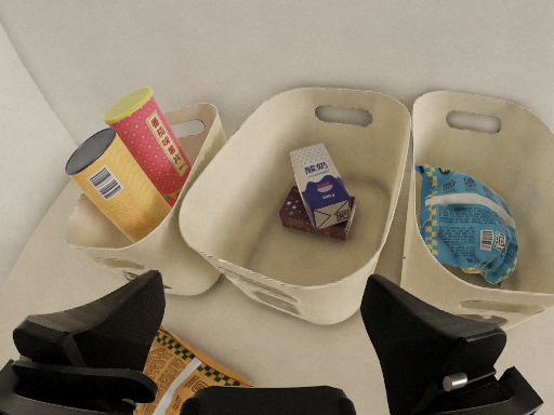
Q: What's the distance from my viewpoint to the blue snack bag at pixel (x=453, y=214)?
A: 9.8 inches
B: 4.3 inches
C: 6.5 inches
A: A
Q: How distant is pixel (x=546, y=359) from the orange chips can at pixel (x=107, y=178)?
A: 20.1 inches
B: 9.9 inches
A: A
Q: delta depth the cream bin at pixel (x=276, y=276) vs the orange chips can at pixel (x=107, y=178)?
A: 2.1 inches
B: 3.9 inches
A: B
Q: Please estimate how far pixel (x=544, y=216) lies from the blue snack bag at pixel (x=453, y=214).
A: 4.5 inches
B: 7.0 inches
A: A
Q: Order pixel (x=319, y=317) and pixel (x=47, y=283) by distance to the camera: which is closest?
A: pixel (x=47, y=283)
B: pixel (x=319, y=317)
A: B
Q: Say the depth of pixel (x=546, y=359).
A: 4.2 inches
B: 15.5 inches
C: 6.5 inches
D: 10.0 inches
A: C
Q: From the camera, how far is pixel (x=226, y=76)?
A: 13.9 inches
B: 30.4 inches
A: A
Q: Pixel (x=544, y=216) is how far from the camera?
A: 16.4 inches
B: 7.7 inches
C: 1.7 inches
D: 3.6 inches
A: B
